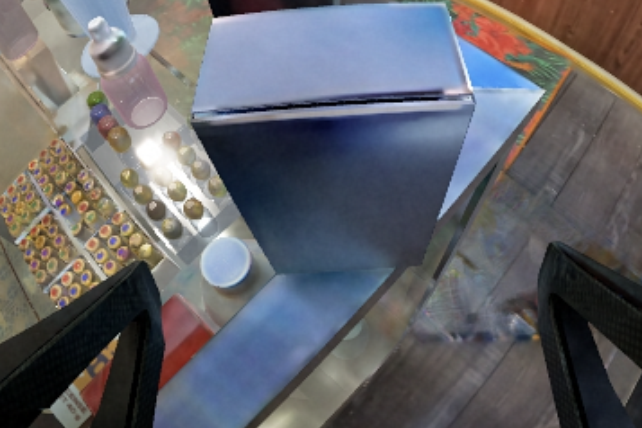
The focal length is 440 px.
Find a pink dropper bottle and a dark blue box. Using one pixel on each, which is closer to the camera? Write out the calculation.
Pink dropper bottle: at (139, 90), depth ≈ 18.7 cm
Dark blue box: at (315, 164), depth ≈ 10.2 cm
Depths: 10.2 < 18.7
Answer: dark blue box
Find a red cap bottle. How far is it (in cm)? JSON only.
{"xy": [4, 11], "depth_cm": 21.1}
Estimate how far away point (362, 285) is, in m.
0.172
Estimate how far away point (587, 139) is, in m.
1.356
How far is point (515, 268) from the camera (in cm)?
115.7
